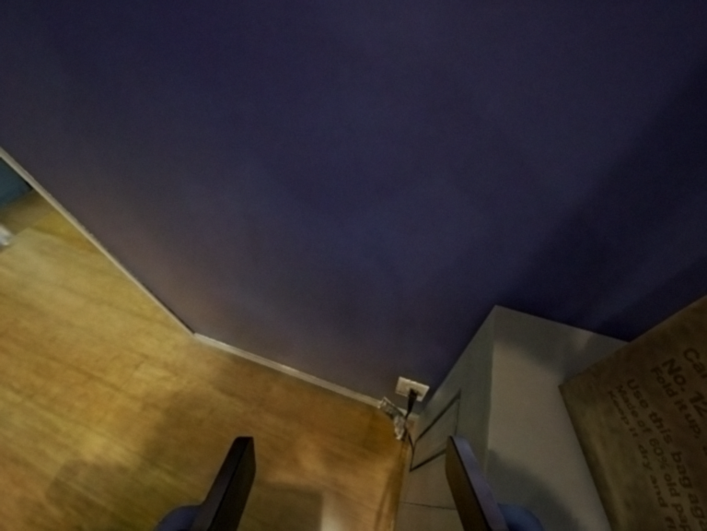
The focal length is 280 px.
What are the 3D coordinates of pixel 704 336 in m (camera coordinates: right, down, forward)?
(0.223, 0.045, 0.178)

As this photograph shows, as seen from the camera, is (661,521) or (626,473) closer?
(661,521)

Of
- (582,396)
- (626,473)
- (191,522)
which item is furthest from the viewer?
(582,396)

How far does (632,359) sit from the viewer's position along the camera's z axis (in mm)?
226

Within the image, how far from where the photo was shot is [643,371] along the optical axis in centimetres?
21.8

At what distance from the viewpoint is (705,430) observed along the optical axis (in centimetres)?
18.1

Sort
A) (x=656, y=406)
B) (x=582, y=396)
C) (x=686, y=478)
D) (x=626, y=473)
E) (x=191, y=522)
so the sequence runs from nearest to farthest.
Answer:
1. (x=191, y=522)
2. (x=686, y=478)
3. (x=656, y=406)
4. (x=626, y=473)
5. (x=582, y=396)

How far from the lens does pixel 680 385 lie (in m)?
0.194

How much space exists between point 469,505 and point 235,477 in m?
0.086

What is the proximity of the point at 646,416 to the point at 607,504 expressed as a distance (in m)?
0.096

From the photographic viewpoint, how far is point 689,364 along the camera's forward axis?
0.618 feet

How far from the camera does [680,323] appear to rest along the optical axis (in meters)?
0.190

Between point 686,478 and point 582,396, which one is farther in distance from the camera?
point 582,396

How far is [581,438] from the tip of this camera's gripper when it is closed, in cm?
28.1

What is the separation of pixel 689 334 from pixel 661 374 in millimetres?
40

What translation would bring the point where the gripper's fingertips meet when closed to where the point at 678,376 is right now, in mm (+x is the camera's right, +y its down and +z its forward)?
(228, -3, 57)

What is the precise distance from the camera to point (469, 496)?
3.91 inches

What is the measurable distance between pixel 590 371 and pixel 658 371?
0.065 metres

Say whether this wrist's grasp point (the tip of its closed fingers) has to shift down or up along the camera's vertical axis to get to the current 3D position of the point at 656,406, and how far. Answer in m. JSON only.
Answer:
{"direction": "down", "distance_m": 0.025}

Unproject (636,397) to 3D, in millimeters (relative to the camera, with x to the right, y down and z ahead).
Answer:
(228, 106, 225)

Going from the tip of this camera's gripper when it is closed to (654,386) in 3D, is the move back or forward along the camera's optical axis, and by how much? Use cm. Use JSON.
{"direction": "forward", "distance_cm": 7.3}

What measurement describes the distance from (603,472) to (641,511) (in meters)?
0.036

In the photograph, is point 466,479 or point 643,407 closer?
point 466,479

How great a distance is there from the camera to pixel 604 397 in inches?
10.09

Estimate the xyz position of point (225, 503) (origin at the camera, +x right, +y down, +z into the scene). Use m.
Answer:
(-0.044, 0.082, 0.096)

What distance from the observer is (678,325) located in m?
0.192
